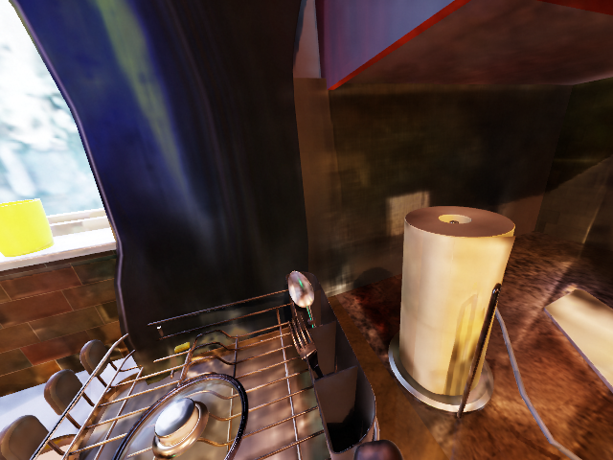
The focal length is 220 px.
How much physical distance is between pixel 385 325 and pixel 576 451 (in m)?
0.304

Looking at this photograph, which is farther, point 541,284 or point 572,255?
point 572,255

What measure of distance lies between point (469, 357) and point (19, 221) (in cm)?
73.3

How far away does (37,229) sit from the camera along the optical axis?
0.434 meters

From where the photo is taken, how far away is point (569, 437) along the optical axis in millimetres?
261

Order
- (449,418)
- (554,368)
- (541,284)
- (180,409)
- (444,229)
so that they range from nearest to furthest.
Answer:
(444,229) → (180,409) → (449,418) → (554,368) → (541,284)

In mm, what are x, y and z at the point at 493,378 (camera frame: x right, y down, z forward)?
(334, 259, 347)

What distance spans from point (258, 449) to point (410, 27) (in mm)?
565

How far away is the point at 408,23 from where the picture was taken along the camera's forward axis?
228 millimetres

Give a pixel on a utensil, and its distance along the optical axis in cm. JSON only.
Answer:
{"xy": [303, 297], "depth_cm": 38.5}

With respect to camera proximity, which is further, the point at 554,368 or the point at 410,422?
the point at 554,368

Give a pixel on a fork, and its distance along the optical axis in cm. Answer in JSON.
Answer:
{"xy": [310, 348], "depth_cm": 28.4}

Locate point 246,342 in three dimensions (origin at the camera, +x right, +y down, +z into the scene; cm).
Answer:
(-11.7, 24.3, 49.2)

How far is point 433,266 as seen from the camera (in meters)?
0.270

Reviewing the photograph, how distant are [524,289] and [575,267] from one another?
232 mm

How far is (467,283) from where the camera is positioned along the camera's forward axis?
9.97 inches

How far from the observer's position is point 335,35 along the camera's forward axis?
38.1cm

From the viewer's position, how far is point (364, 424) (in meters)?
0.249

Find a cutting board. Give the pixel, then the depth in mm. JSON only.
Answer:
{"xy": [586, 325], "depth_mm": 389}

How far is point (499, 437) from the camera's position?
27.8 cm
